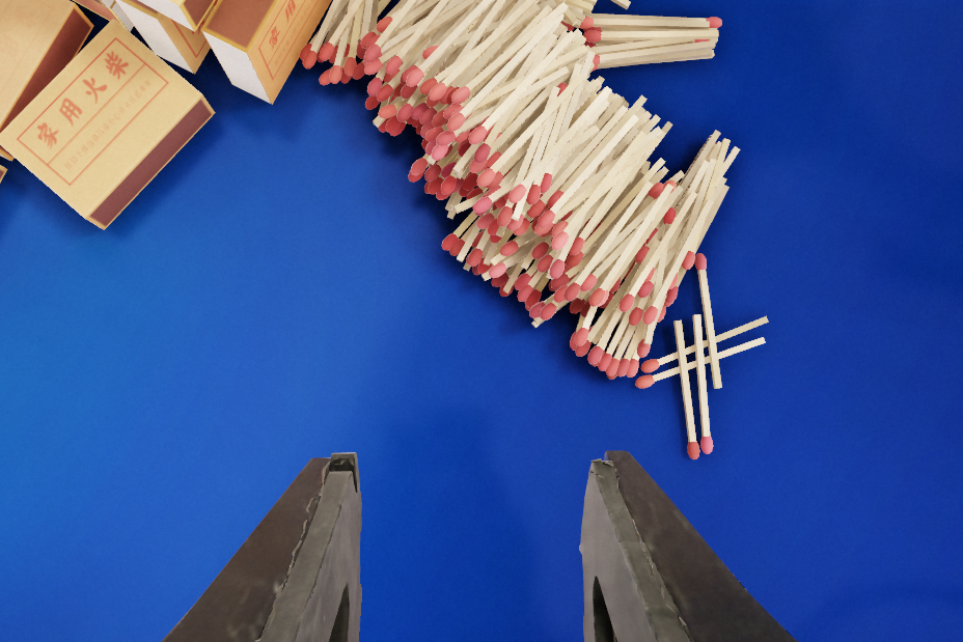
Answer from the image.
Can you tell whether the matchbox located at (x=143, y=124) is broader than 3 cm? yes
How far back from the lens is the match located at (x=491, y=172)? approx. 23.0 cm
